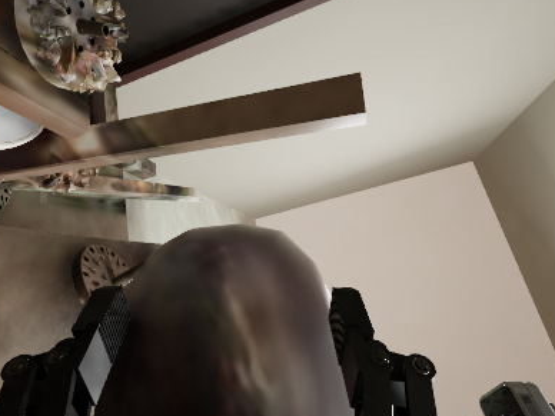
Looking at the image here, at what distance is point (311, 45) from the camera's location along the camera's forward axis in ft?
4.560

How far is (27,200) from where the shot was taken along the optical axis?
0.539 m

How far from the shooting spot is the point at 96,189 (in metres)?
0.518

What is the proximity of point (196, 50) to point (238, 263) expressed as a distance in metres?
0.816

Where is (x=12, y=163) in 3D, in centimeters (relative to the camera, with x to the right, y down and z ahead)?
(-24.0, -4.0, 28.1)

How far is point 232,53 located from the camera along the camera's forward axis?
4.343 feet

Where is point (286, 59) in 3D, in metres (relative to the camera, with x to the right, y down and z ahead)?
(0.039, -0.669, 1.443)

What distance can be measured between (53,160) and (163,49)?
664 mm

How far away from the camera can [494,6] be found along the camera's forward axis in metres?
1.434

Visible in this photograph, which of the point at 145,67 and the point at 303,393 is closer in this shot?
the point at 303,393

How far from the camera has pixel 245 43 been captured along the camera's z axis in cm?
128.6

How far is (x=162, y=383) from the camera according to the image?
0.346 feet

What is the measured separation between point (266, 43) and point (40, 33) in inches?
49.27

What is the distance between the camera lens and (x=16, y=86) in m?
0.211

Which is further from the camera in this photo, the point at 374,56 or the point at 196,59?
the point at 374,56

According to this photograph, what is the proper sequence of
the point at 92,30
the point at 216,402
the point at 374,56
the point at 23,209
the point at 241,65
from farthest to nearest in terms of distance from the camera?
1. the point at 374,56
2. the point at 241,65
3. the point at 23,209
4. the point at 92,30
5. the point at 216,402

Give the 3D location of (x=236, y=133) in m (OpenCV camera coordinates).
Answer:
(-0.030, -0.054, 0.231)

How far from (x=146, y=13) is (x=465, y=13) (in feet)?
4.545

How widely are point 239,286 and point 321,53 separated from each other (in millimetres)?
1535

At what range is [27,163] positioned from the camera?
276mm

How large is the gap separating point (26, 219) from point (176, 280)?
55.2cm

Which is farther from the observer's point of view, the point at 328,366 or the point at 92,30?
the point at 92,30

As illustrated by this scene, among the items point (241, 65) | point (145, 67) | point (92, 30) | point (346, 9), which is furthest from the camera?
point (241, 65)
